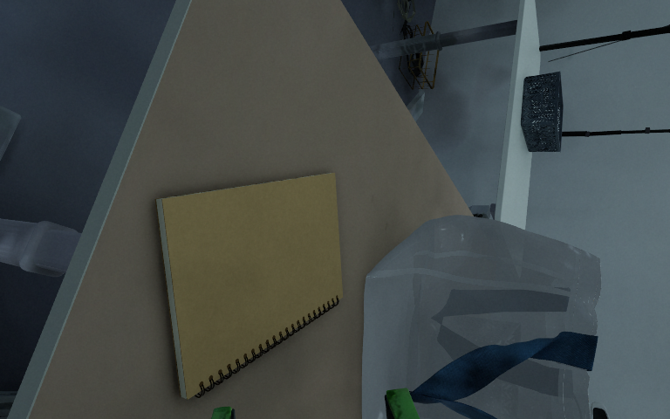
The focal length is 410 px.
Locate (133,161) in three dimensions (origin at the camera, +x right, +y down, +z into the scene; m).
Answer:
(-0.123, -0.029, 0.251)

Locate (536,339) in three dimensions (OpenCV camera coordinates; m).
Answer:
(0.209, 0.134, 0.427)

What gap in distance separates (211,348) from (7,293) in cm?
93.4

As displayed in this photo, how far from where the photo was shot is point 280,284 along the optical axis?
1.180ft

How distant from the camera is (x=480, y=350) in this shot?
441mm

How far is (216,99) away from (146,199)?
0.306ft

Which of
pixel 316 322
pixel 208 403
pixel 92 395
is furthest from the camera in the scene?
pixel 316 322

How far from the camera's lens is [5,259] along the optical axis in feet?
2.000

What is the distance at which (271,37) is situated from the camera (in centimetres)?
35.4

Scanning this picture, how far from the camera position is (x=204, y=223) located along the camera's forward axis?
28.7 cm

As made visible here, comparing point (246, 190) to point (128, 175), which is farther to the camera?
point (246, 190)

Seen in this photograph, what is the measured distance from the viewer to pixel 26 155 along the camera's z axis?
0.967 metres

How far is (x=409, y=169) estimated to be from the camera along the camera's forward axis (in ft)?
2.084

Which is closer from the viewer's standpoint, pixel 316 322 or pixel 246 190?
pixel 246 190

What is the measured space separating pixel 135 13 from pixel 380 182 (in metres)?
1.036

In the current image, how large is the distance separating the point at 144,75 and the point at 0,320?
2.396 ft

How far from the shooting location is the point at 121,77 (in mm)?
1153

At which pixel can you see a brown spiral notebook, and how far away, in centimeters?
[269, 261], 34.6 centimeters
